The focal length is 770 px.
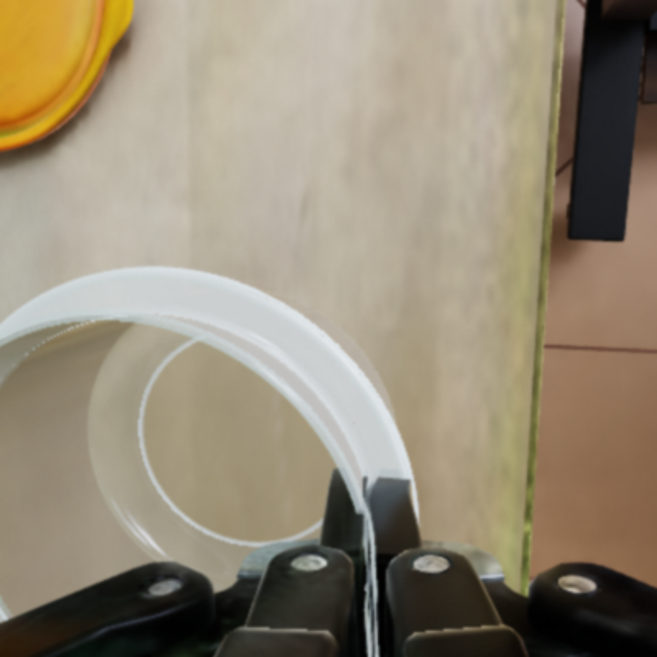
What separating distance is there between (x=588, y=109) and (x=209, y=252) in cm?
83.4

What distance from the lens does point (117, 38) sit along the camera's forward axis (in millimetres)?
195

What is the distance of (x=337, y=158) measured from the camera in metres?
0.20

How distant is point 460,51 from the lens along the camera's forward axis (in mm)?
185

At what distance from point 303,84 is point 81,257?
3.01 inches

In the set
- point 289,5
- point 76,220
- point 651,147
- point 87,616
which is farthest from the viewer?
point 651,147

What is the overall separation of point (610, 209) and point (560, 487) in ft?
1.37

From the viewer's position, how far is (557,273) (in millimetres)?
1055

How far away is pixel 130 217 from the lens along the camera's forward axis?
0.21 meters

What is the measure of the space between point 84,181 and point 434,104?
0.10 metres

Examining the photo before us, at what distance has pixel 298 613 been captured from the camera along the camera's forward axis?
3.52 inches

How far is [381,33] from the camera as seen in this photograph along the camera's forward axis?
188mm

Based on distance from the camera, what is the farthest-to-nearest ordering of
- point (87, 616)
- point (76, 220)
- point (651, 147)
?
point (651, 147) > point (76, 220) > point (87, 616)

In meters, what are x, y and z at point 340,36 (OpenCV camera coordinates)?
(0.003, -0.072, 0.191)

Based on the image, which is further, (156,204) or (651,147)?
(651,147)

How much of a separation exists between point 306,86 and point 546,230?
0.07 meters

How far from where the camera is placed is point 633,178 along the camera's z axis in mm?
1014

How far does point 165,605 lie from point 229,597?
0.01m

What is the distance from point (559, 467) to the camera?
3.608 ft

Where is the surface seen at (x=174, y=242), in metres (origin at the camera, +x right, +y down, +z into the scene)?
(-0.041, -0.023, 0.208)

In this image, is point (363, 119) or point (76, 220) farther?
point (76, 220)

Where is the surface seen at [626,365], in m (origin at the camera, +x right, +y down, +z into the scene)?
(0.422, 0.052, 1.056)
